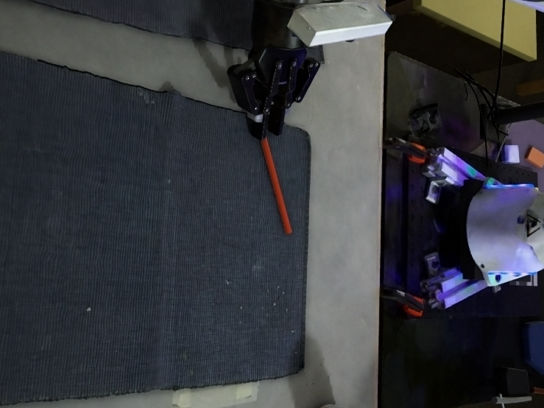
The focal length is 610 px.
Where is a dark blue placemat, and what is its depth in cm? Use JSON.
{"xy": [68, 218], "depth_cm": 61.0}
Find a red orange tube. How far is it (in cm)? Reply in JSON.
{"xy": [271, 172], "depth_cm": 78.7}
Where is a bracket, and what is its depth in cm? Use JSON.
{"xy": [424, 119], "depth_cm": 105.0}
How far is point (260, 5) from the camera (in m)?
0.675
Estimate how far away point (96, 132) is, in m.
0.638
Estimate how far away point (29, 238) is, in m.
0.583
